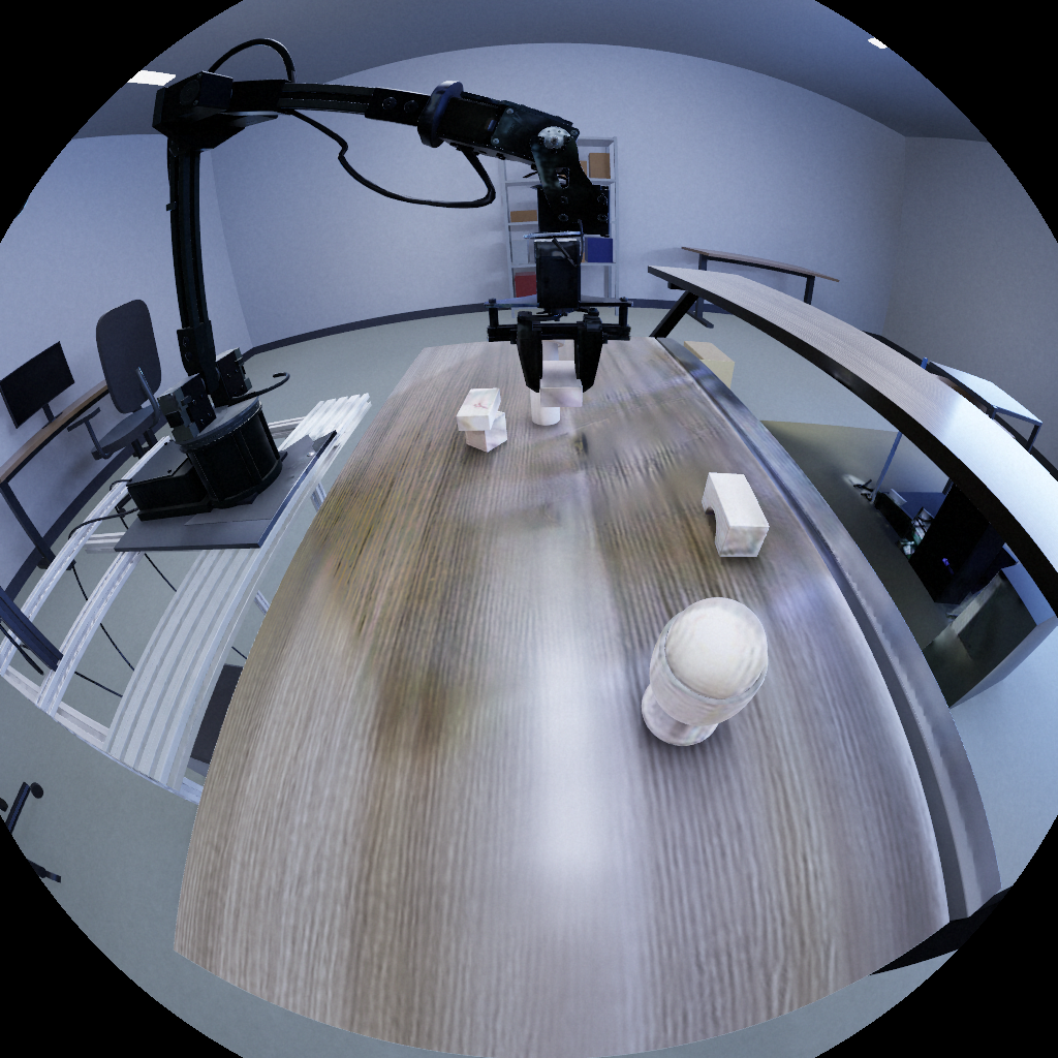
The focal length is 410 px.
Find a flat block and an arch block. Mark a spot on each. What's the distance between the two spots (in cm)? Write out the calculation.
Flat block: at (564, 378), depth ≈ 28.1 cm
Arch block: at (738, 510), depth ≈ 25.3 cm
Gap across the image ≈ 14.9 cm
Depth gap = 28.1 − 25.3 = 2.8 cm
Distance = √(gap across the image² + depth gap²) = √(14.9² + 2.8²) = 15.2 cm
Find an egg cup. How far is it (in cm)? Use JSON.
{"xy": [686, 712], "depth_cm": 14.2}
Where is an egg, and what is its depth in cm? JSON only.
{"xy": [734, 639], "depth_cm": 13.0}
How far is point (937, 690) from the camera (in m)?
0.149
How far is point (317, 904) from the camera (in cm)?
11.5
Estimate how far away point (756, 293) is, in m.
0.400
